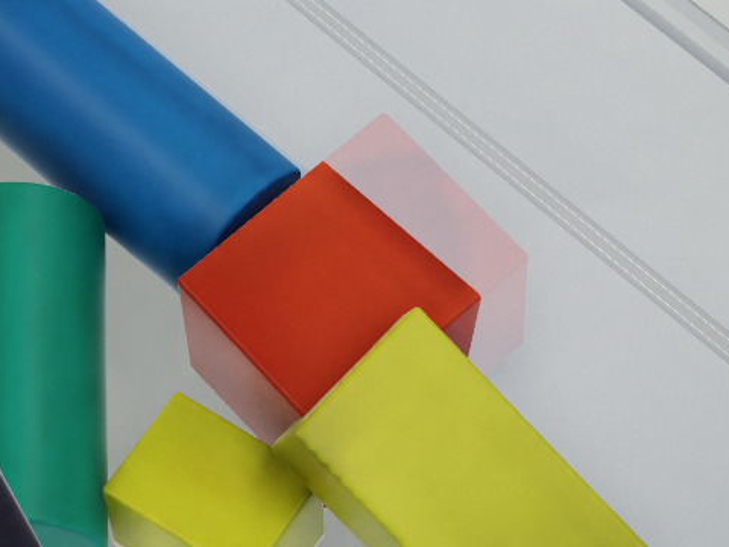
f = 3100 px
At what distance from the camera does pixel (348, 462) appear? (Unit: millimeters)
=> 473 millimeters
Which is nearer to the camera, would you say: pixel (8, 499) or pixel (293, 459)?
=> Pixel (8, 499)
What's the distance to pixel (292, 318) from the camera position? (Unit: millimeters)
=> 488 millimeters
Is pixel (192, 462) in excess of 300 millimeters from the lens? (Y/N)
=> Y
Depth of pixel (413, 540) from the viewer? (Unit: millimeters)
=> 473 millimeters
